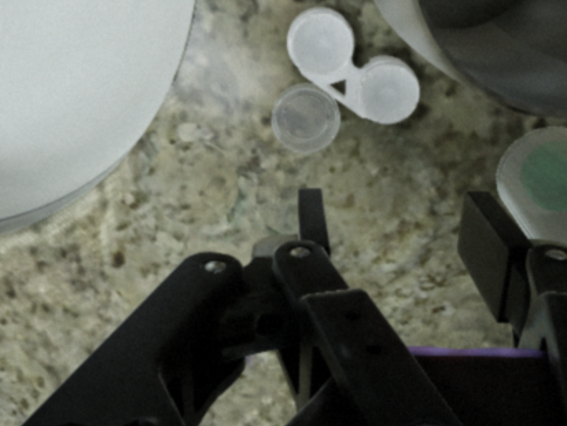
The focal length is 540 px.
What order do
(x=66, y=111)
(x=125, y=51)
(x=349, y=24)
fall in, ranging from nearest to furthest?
(x=349, y=24) < (x=125, y=51) < (x=66, y=111)

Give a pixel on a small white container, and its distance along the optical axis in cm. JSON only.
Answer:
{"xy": [371, 99], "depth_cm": 22.5}

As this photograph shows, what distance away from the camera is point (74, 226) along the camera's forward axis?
0.260 meters

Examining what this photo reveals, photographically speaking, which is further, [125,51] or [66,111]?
[66,111]

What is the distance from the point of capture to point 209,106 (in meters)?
0.233

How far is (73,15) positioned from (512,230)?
1.037ft

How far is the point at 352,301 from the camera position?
99 millimetres

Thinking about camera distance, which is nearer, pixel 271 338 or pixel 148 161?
pixel 271 338

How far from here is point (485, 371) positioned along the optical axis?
0.093 meters

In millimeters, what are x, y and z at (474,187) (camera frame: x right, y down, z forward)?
(87, -12, 249)

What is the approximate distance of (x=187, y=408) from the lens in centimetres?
10.6

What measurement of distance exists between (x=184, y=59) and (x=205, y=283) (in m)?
0.140

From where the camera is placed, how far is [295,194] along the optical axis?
0.251m

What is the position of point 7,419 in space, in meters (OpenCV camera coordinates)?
(-0.154, 0.114, 0.315)

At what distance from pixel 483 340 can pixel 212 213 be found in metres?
0.152

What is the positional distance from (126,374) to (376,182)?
0.178m

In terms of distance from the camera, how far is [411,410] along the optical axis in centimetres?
7.6

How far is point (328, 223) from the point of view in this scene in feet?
0.846
